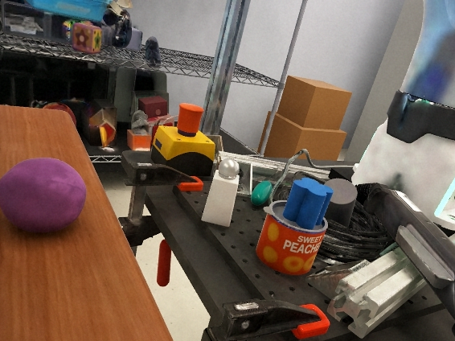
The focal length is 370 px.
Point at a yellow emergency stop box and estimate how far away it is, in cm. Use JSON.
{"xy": [170, 149], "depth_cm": 55.4}
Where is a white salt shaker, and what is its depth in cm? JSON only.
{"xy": [222, 190], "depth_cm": 43.0}
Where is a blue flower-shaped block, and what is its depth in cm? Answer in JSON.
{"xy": [314, 204], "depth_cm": 37.1}
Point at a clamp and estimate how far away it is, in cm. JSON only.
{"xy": [134, 225], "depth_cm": 50.0}
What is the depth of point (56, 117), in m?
0.544
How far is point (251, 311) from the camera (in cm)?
27.6
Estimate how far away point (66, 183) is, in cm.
28.7
